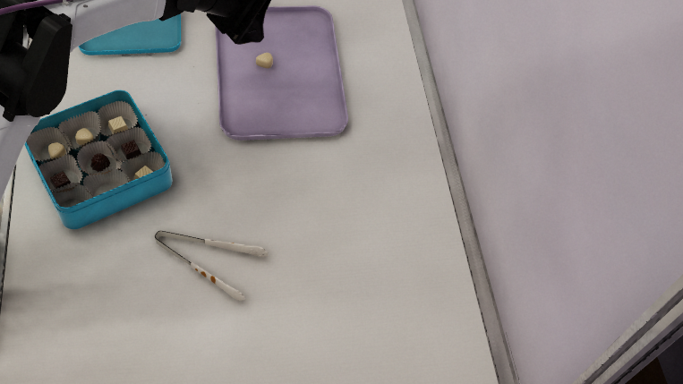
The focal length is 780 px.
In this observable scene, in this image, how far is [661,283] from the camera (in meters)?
0.75

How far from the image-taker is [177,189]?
125.2cm

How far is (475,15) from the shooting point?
1215 millimetres

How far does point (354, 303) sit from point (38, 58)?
0.56 m

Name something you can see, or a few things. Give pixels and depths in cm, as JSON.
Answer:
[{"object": "paper cup", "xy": [93, 127], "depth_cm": 129.6}, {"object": "teal box", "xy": [71, 217], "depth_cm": 116.7}]

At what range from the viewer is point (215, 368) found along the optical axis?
3.598 feet

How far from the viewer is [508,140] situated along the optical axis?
1.11m

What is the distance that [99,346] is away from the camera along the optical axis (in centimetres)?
109.8

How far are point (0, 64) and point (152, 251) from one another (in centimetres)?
37.8

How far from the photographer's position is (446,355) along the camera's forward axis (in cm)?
113.9

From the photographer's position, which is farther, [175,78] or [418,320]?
[175,78]

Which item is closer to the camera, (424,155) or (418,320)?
(418,320)

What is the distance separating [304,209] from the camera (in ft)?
4.11

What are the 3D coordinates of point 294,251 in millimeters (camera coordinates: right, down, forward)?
(-74, 92, 1210)

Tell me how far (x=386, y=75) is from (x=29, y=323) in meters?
0.73

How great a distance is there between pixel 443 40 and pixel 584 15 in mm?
542

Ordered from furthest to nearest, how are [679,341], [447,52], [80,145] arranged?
[447,52] > [80,145] > [679,341]

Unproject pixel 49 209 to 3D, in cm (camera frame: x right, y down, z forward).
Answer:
(-45.6, 2.7, 121.1)
